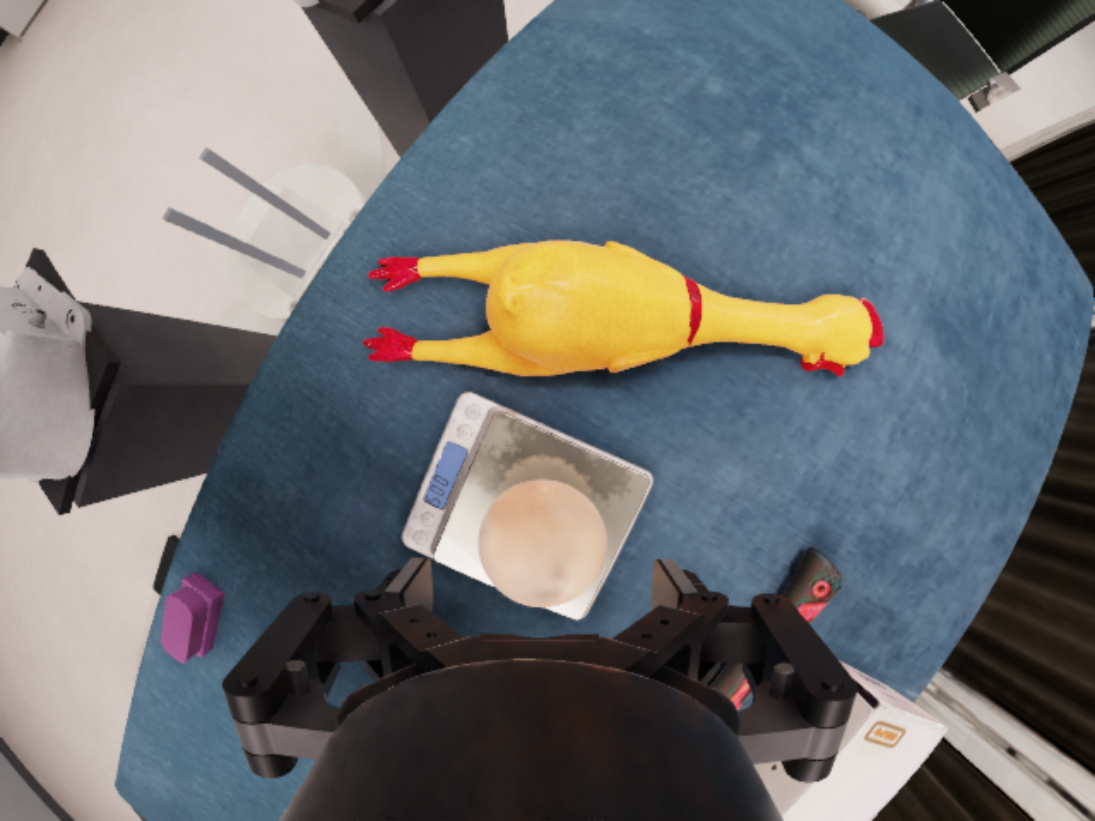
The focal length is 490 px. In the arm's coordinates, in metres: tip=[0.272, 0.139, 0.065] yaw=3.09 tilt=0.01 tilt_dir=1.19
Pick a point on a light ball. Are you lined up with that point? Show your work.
Light ball: pixel (532, 520)
Going straight down, the gripper lands at: (542, 563)
Offset right in the image: about -0.005 m
Offset up in the image: about 0.017 m
Image right, in the arm's axes = (cos(yaw), sin(yaw)) = (cos(3.09), sin(3.09)) = (-0.999, 0.052)
Image up, in the arm's axes = (-sin(yaw), cos(yaw)) = (-0.052, -0.999)
Move = offset right * image right + offset up * image up = -0.005 * (-0.999, 0.052) + 0.017 * (-0.052, -0.999) = (0.004, -0.017) m
Goal = tip + move = (0.272, 0.139) + (0.004, -0.017) = (0.276, 0.122) m
Length of the move = sqrt(0.004^2 + (-0.017)^2) = 0.017 m
Lined up (within 0.02 m)? 0.017 < 0.02, so yes
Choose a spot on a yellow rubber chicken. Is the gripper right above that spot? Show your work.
Yellow rubber chicken: pixel (591, 303)
Going straight down, the gripper lands at: (542, 563)
Offset right in the image: about 0.022 m
Offset up in the image: about 0.114 m
Image right, in the arm's axes = (cos(yaw), sin(yaw)) = (cos(3.09), sin(3.09)) = (-0.999, 0.052)
Image up, in the arm's axes = (-sin(yaw), cos(yaw)) = (-0.052, -0.999)
Move = offset right * image right + offset up * image up = 0.022 * (-0.999, 0.052) + 0.114 * (-0.052, -0.999) = (-0.028, -0.113) m
Goal = tip + move = (0.272, 0.139) + (-0.028, -0.113) = (0.244, 0.026) m
Length of the move = sqrt((-0.028)^2 + (-0.113)^2) = 0.116 m
Lined up (within 0.02 m)? 0.116 >= 0.02, so no
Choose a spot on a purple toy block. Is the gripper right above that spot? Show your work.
Purple toy block: pixel (182, 633)
Going straight down, the gripper lands at: (542, 563)
Offset right in the image: about -0.263 m
Offset up in the image: about -0.100 m
Image right, in the arm's axes = (cos(yaw), sin(yaw)) = (cos(3.09), sin(3.09)) = (-0.999, 0.052)
Image up, in the arm's axes = (-sin(yaw), cos(yaw)) = (-0.052, -0.999)
Move = offset right * image right + offset up * image up = -0.263 * (-0.999, 0.052) + (-0.100) * (-0.052, -0.999) = (0.268, 0.086) m
Goal = tip + move = (0.272, 0.139) + (0.268, 0.086) = (0.540, 0.225) m
Length of the move = sqrt(0.268^2 + 0.086^2) = 0.281 m
Lined up (within 0.02 m)? 0.281 >= 0.02, so no
